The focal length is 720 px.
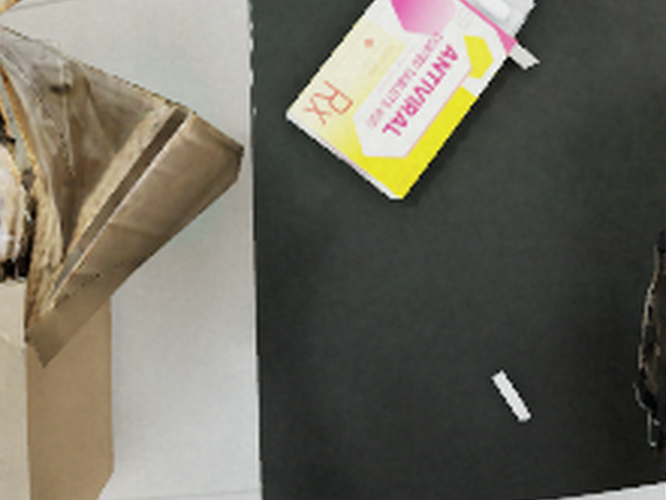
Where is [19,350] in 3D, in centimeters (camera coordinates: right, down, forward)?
(-14.0, 4.6, 29.8)

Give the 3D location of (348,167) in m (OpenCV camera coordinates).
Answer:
(0.008, -0.044, 0.378)

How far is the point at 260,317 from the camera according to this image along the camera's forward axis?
0.38 metres

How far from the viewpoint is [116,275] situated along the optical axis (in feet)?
1.10

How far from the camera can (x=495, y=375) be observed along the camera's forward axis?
39.4 cm

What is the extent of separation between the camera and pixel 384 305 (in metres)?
0.39

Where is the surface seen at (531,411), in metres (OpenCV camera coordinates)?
(0.115, 0.093, 0.397)

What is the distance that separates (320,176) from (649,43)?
0.21m

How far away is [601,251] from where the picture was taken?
39.5 cm

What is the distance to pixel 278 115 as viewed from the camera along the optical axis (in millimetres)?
373

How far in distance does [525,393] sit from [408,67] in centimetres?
19.3

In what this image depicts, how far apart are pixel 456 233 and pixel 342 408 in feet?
0.37

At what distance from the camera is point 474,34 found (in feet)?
1.16

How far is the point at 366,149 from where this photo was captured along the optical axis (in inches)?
13.92

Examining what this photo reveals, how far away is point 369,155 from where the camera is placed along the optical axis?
0.35 meters
